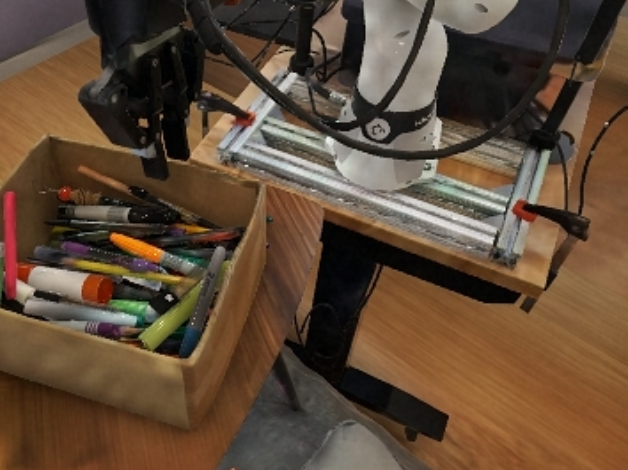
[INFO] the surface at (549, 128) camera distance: 43 inches
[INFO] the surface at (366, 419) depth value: 46 inches
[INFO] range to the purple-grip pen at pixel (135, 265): 20 inches
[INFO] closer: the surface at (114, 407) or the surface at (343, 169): the surface at (114, 407)
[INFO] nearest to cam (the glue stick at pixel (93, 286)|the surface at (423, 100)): the glue stick at pixel (93, 286)
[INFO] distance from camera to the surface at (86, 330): 19 inches
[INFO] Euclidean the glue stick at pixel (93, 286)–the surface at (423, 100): 21 inches
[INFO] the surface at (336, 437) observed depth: 33 inches
